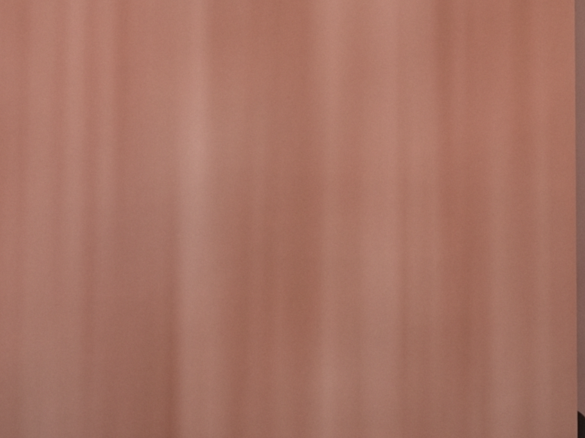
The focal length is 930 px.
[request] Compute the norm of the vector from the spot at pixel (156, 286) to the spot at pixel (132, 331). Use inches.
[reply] 0.2 inches
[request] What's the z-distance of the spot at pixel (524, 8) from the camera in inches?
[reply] 3.9 inches
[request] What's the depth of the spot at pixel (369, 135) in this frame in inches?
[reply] 3.9 inches
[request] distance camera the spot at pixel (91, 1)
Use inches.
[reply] 3.8 inches
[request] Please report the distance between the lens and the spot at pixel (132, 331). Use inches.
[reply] 3.8 inches
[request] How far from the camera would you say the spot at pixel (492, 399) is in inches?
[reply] 3.9 inches
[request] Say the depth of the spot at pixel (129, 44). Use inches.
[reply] 3.8 inches
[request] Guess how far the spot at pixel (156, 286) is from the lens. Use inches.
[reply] 3.9 inches
